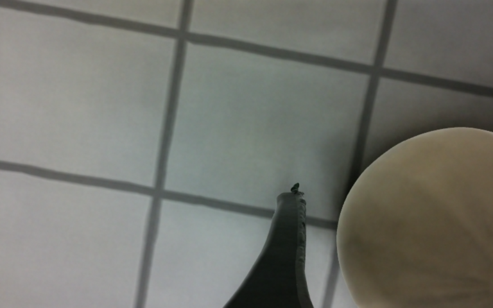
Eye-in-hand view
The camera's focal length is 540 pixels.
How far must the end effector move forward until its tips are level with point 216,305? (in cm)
0.6 centimeters
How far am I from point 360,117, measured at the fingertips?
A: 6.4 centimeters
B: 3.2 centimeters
B
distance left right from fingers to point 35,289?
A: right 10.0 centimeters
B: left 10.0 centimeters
B
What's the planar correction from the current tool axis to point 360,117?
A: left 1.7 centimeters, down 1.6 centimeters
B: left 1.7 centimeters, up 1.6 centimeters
B
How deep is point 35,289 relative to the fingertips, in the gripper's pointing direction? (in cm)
0.8 centimeters
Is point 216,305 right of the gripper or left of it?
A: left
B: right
A
